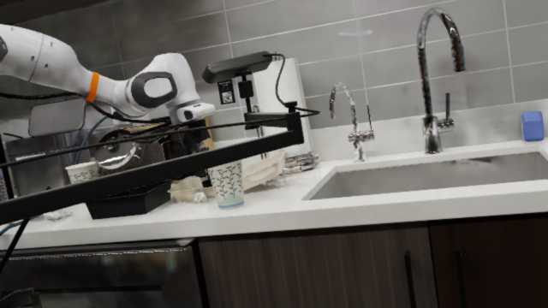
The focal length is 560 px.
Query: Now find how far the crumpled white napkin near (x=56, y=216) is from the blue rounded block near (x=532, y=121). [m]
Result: About 1.28 m
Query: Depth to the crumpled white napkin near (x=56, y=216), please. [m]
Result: About 1.46 m
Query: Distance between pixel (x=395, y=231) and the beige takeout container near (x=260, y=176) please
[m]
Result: About 0.41 m
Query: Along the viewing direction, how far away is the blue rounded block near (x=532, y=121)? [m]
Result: About 1.48 m
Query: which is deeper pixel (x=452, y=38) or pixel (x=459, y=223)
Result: Pixel (x=452, y=38)
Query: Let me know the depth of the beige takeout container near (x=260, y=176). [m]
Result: About 1.39 m
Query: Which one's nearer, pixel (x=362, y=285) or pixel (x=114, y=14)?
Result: Pixel (x=362, y=285)
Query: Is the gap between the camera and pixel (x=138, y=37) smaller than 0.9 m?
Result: Nope
